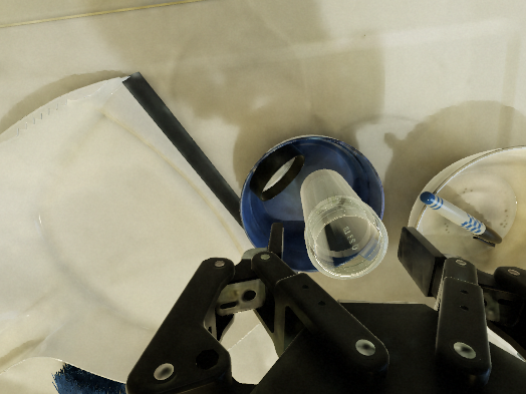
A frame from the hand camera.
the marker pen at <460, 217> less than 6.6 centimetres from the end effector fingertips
No.

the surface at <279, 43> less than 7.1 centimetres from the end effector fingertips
No.

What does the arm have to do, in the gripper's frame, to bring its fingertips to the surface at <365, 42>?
Right 2.9 centimetres, then up 12.3 centimetres, then forward 8.5 centimetres.

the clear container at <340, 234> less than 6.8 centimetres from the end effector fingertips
Yes.

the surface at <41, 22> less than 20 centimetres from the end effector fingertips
No.

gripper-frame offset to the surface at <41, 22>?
Left 22.0 centimetres, then up 13.6 centimetres, then forward 8.3 centimetres.

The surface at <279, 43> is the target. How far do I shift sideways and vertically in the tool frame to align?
Left 3.9 centimetres, then up 12.2 centimetres.

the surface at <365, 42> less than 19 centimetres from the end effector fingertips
Yes.

